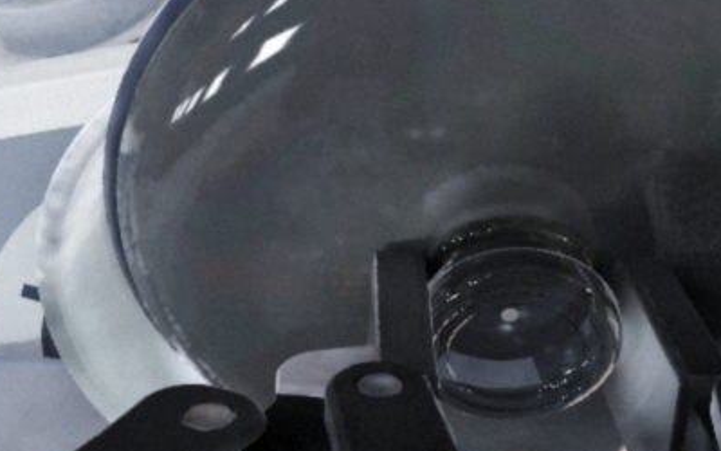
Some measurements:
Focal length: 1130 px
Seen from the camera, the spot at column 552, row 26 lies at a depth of 14.0 centimeters.
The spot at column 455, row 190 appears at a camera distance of 15.5 centimeters.
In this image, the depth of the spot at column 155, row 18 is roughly 15.5 centimeters.
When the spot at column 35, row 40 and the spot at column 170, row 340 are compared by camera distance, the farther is the spot at column 35, row 40.
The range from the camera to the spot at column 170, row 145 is 15.6 centimeters.
